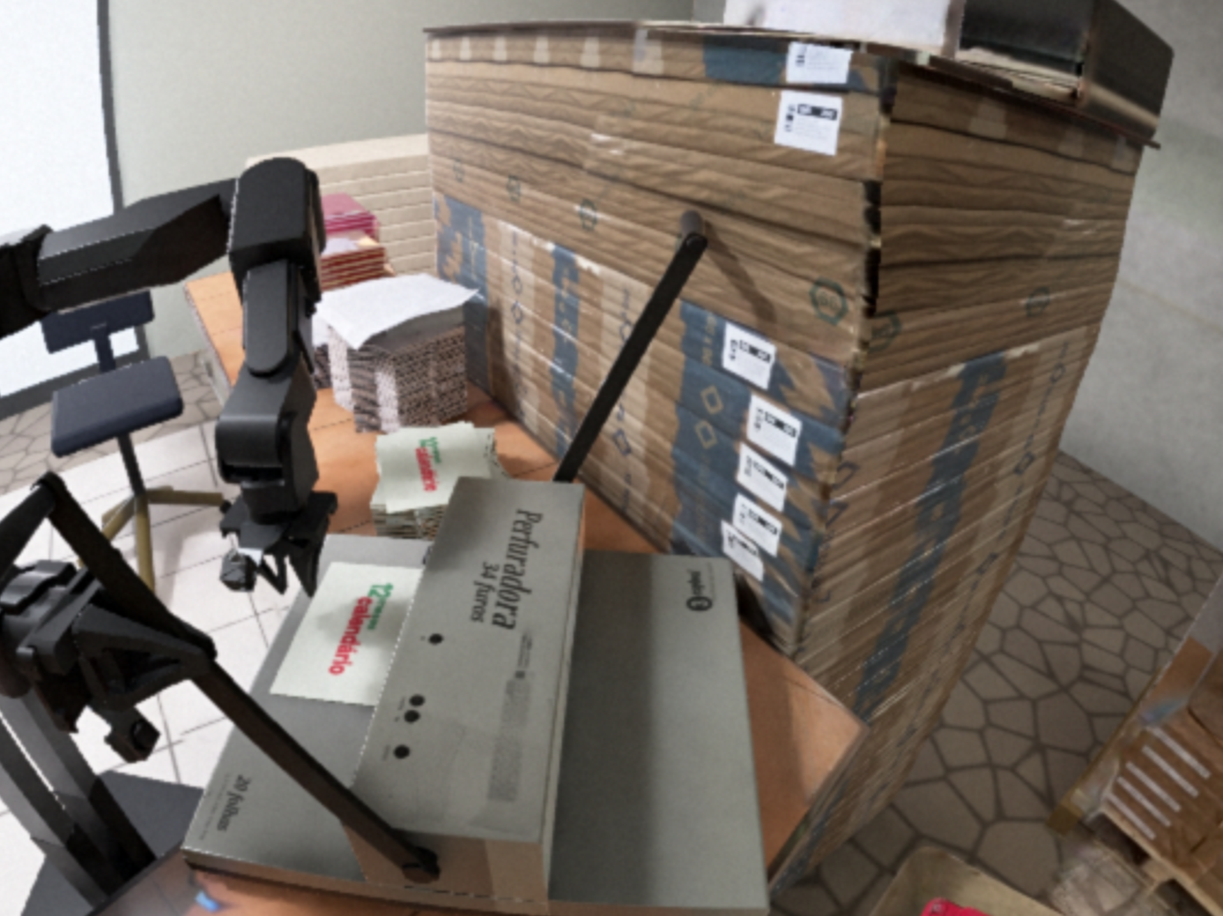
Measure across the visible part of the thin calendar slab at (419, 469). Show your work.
Real size ≈ 14.0 cm
Endpoints: (381, 475), (485, 459)
Apparent size = √((485 - 381)² + (475 - 459)²) = 105 px
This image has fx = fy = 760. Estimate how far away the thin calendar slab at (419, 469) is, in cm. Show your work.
Depth = focal length · real size / apparent size = 760 · 14.0 / 105 = 101.3 cm
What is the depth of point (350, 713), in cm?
64.1
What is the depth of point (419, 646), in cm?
59.5
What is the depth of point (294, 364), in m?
0.586
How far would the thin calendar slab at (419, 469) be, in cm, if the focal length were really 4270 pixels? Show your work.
Depth = focal length · real size / apparent size = 4270 · 14.0 / 105 = 569.3 cm
